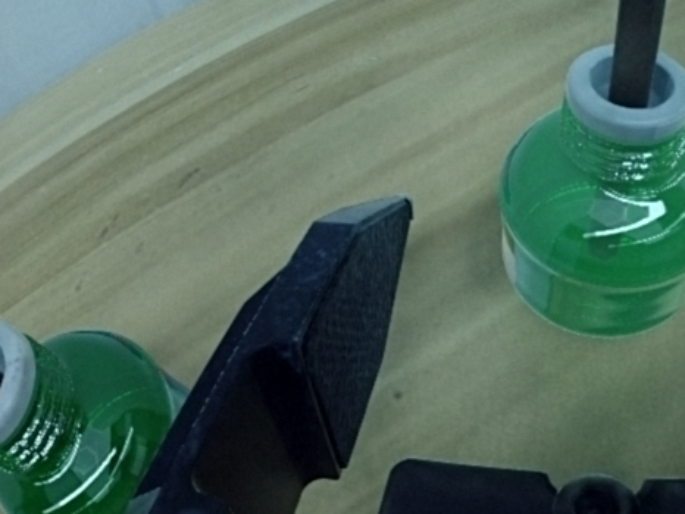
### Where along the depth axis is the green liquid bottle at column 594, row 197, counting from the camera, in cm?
That's 9.3 centimetres.

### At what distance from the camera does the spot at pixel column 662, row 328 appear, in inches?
The spot at pixel column 662, row 328 sits about 4.4 inches away.

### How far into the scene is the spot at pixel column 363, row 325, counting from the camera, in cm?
8.9 centimetres, roughly.

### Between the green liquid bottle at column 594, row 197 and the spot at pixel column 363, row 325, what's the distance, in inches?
Best guess: 1.7 inches.

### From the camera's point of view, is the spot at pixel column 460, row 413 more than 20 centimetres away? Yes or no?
no

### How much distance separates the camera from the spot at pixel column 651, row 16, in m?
It's roughly 0.070 metres from the lens.

